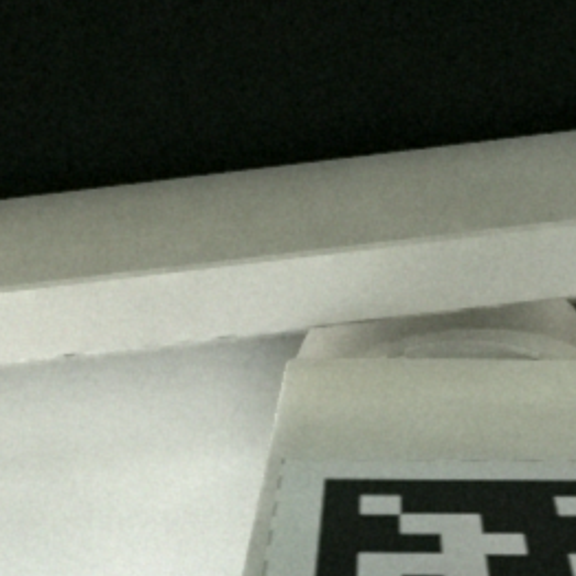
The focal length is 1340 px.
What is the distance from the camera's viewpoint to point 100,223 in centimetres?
12.3

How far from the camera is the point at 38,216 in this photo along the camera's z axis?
0.13m

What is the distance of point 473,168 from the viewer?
0.12 metres

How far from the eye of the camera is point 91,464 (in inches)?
5.47

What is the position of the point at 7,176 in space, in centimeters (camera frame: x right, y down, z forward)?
(-2.8, -1.1, 13.8)

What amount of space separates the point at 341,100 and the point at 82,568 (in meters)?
0.06

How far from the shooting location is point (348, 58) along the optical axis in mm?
132

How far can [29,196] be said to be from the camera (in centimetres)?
13.8

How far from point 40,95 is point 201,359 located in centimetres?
3.0

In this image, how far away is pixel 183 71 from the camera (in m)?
0.13

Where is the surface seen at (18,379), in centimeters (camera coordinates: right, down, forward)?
(-2.7, 0.9, 13.6)

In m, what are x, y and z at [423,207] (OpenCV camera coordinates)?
(0.011, -0.007, 0.113)

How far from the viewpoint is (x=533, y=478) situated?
8.5 centimetres

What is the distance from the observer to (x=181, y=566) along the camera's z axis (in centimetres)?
14.2
